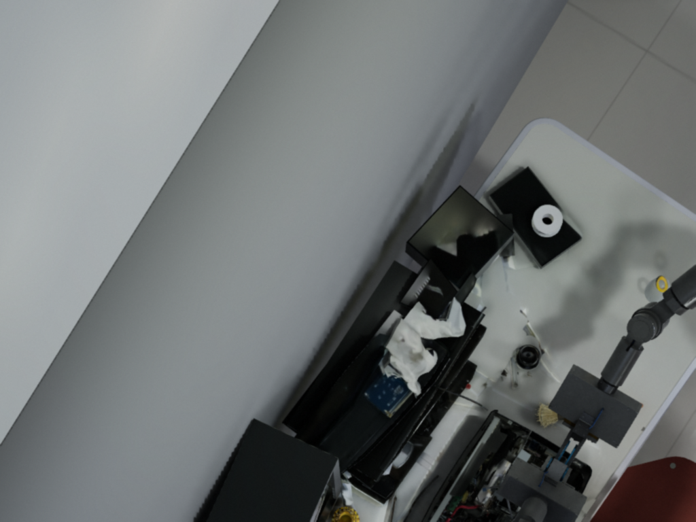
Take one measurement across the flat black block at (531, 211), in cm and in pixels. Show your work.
Physical size ≈ 17.8 cm
Opposite edges: (509, 180), (563, 253)
Apparent size = √((563 - 509)² + (253 - 180)²) = 91 px
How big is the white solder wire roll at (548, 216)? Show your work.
Physical size ≈ 6.4 cm
Opposite edges: (542, 236), (552, 205)
Apparent size = √((552 - 542)² + (236 - 205)²) = 33 px
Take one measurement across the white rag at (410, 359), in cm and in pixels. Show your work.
Physical size ≈ 9.6 cm
Opposite edges: (385, 346), (430, 370)
Apparent size = √((430 - 385)² + (370 - 346)²) = 51 px
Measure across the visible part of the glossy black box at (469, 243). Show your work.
Physical size ≈ 15.0 cm
Opposite edges: (435, 211), (491, 264)
Apparent size = √((491 - 435)² + (264 - 211)²) = 77 px
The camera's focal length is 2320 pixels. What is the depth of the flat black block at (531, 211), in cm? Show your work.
Distance = focal length × physical size / apparent size = 2320 × 17.8 / 91 = 453.8 cm
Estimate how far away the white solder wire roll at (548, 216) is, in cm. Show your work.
Distance = focal length × physical size / apparent size = 2320 × 6.4 / 33 = 449.9 cm
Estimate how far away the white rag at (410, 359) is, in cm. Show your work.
Distance = focal length × physical size / apparent size = 2320 × 9.6 / 51 = 436.7 cm
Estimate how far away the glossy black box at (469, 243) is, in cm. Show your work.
Distance = focal length × physical size / apparent size = 2320 × 15.0 / 77 = 451.9 cm
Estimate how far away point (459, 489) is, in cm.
430.4
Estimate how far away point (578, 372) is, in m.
4.176
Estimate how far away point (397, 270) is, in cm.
441.5
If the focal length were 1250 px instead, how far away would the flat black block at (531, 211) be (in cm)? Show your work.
Distance = focal length × physical size / apparent size = 1250 × 17.8 / 91 = 244.5 cm
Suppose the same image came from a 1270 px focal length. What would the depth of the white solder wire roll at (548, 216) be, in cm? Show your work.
Distance = focal length × physical size / apparent size = 1270 × 6.4 / 33 = 246.3 cm
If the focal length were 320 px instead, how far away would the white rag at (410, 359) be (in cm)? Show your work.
Distance = focal length × physical size / apparent size = 320 × 9.6 / 51 = 60.2 cm
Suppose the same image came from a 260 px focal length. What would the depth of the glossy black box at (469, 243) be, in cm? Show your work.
Distance = focal length × physical size / apparent size = 260 × 15.0 / 77 = 50.6 cm
